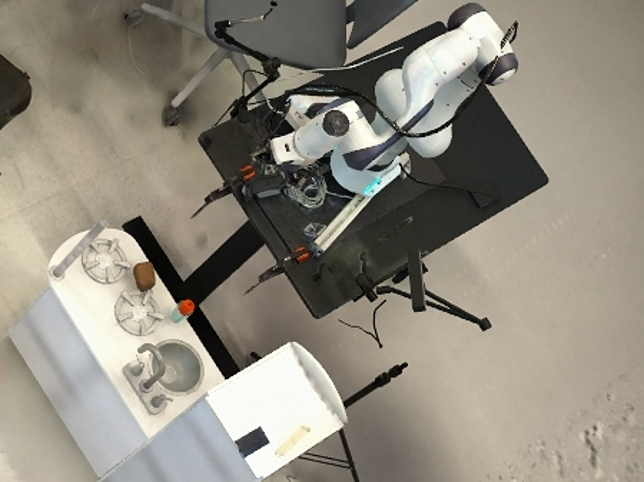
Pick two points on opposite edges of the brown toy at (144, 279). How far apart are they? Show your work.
True size ≈ 7.8 cm
Endpoints: (142, 261), (146, 290)
Apparent size = √((146 − 142)² + (290 − 261)²) = 29 px
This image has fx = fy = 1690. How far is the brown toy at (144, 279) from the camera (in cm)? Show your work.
Depth = focal length × true size ÷ apparent size = 1690 × 7.8 ÷ 29 = 454.6 cm
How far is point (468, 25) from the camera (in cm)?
412.1
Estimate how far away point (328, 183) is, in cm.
468.9
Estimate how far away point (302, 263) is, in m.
4.555
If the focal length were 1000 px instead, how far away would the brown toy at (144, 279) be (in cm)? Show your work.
Depth = focal length × true size ÷ apparent size = 1000 × 7.8 ÷ 29 = 269.0 cm
